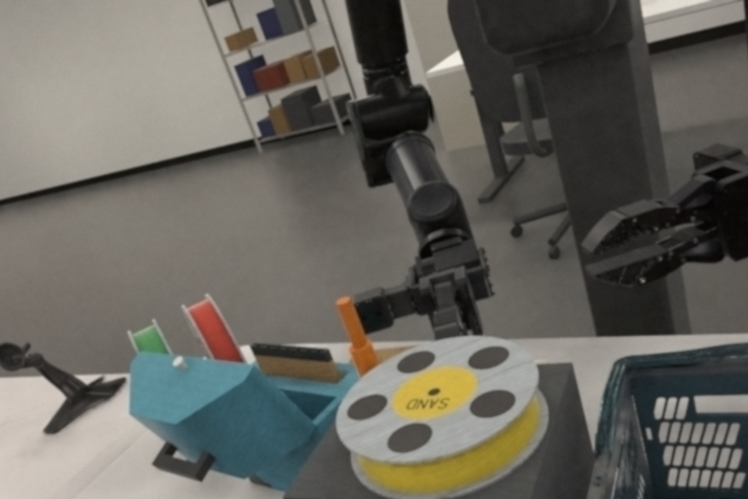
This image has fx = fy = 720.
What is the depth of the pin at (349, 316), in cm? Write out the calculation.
Physical size: about 5.2 cm
Opposite edges: (342, 297), (361, 347)
Apparent size = sqrt((361 - 342)^2 + (347 - 297)^2) = 53 px
Depth = focal length * physical size / apparent size = 720 * 5.2 / 53 = 70.6 cm
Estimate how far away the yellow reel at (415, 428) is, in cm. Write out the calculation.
Physical size: about 15.0 cm
Opposite edges: (350, 450), (537, 388)
Apparent size = sqrt((537 - 350)^2 + (450 - 388)^2) = 197 px
Depth = focal length * physical size / apparent size = 720 * 15.0 / 197 = 54.8 cm
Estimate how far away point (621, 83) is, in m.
1.139
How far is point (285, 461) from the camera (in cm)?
84.0
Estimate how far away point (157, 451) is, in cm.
107.4
